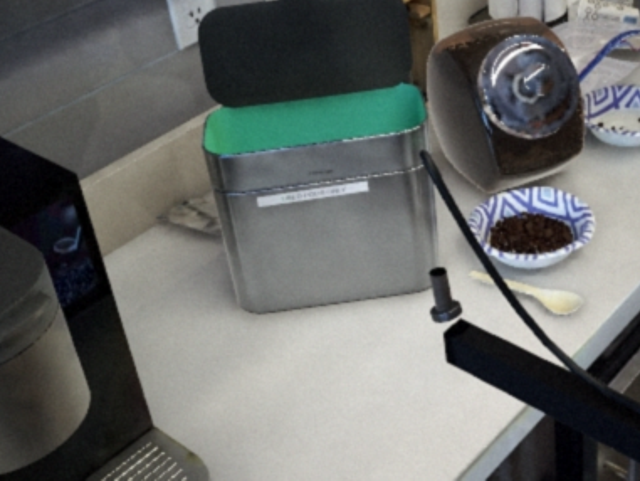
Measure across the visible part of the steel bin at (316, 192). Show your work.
Physical size ≈ 24.0 cm
Edge pixels: (205, 162), (429, 131)
Size in the image = sqrt((429 - 205)^2 + (162 - 131)^2) = 226 px
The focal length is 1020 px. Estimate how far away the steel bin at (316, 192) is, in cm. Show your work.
Depth = focal length * physical size / size in the image = 1020 * 24.0 / 226 = 108.3 cm
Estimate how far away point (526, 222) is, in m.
1.262
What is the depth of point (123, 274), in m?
1.273
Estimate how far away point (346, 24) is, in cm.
114.4
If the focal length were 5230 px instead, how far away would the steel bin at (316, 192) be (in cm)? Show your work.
Depth = focal length * physical size / size in the image = 5230 * 24.0 / 226 = 555.4 cm
